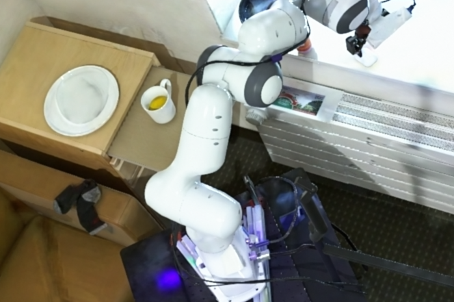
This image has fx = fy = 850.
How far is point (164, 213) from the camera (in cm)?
202.9
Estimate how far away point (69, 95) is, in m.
2.807
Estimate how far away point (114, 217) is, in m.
2.606
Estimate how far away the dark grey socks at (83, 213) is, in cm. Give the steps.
True span ~ 17.7 cm
Edges: (69, 185), (94, 234)
Span in the image = sqrt((94 - 69)**2 + (234 - 185)**2) = 55 px
Distance from the camera = focal length * true span / span in the image = 850 * 17.7 / 55 = 273.5 cm
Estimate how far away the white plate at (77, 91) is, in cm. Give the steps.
True span ~ 26.3 cm
Edges: (53, 129), (109, 72)
Span in the image = sqrt((109 - 53)**2 + (129 - 72)**2) = 80 px
Distance from the camera = focal length * true span / span in the image = 850 * 26.3 / 80 = 279.4 cm
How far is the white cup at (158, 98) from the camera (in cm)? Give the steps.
True span ~ 11.9 cm
Edges: (151, 87), (171, 118)
Span in the image = sqrt((171 - 151)**2 + (118 - 87)**2) = 37 px
Distance from the camera = focal length * true span / span in the image = 850 * 11.9 / 37 = 273.4 cm
